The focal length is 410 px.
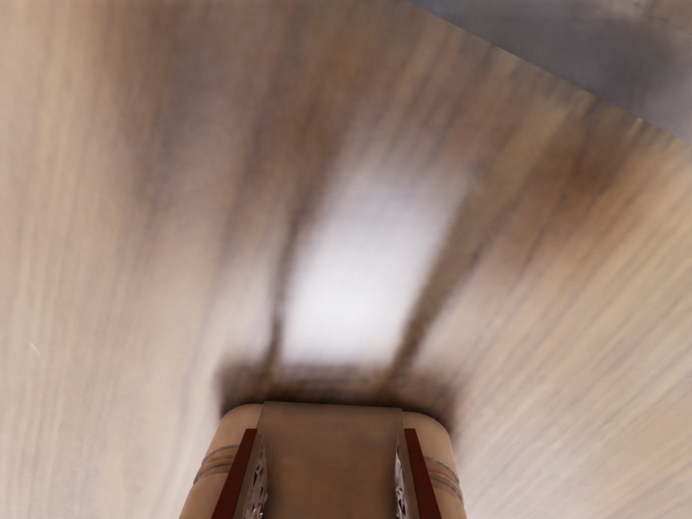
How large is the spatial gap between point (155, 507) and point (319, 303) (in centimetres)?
15.6

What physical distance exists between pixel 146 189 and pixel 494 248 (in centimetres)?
11.1

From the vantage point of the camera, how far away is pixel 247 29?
0.348ft

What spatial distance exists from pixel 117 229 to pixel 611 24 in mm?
152

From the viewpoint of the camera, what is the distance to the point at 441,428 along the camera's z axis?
163 millimetres

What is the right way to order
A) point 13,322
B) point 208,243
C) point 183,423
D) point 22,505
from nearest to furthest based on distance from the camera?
point 208,243, point 13,322, point 183,423, point 22,505

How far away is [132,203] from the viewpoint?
13.1cm

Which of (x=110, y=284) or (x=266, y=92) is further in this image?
(x=110, y=284)

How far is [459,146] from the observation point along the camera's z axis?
0.116 m

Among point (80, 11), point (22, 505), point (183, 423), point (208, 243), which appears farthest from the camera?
point (22, 505)

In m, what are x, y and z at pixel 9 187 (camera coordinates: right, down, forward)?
(-0.108, -0.023, 0.131)

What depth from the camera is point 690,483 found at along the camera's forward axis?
0.574 ft

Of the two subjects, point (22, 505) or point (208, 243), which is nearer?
point (208, 243)

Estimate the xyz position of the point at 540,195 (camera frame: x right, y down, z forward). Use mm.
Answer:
(57, -19, 121)

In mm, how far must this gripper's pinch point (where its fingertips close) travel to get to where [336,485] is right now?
10

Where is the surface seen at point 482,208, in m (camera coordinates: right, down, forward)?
(0.041, -0.015, 0.124)

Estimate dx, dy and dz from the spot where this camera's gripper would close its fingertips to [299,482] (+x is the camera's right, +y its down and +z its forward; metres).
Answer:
(-0.010, 0.009, 0.004)

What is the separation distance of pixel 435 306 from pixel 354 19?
0.090 meters

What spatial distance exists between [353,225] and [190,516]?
10.5 cm

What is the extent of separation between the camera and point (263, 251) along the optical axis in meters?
0.136

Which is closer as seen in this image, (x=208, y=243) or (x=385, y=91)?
(x=385, y=91)

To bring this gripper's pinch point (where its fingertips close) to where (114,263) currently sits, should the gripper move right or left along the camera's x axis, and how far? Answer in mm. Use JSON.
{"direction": "left", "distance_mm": 75}

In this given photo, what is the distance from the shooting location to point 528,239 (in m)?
0.128

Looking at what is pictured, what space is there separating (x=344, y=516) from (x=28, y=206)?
14.1 cm

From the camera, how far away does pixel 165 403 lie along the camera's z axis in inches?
6.81

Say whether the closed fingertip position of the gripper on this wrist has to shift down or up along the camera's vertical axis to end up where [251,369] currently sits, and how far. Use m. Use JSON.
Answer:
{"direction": "up", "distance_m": 0.021}

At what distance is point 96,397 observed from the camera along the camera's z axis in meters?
0.174
